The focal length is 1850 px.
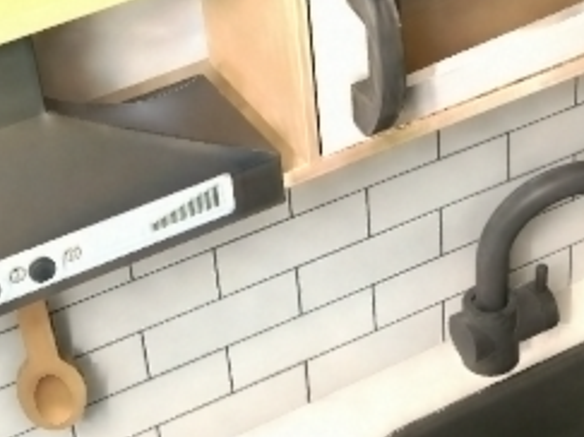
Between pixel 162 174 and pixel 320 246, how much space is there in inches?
9.36

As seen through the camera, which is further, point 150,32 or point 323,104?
point 150,32

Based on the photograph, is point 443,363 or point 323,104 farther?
point 443,363

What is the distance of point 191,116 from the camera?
2.909 ft

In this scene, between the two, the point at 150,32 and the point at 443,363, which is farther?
the point at 443,363

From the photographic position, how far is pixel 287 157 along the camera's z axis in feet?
2.958

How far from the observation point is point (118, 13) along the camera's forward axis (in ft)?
3.056

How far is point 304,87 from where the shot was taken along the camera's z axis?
86.7 cm

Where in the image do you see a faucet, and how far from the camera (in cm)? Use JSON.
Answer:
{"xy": [493, 334], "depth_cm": 112.9}

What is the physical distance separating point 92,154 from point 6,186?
42mm

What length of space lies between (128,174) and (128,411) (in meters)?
0.260

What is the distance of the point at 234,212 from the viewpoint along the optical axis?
0.879 m

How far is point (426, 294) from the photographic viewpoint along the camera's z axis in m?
1.145

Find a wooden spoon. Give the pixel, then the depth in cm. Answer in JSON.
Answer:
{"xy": [51, 380], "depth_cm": 100.5}

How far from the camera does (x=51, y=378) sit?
3.289ft

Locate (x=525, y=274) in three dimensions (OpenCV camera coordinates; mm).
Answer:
(149, 36, 1182)

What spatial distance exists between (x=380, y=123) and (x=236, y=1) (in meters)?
0.096

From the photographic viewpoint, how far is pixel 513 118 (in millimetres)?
1097

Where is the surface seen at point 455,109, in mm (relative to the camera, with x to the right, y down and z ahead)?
(82, -55, 923)
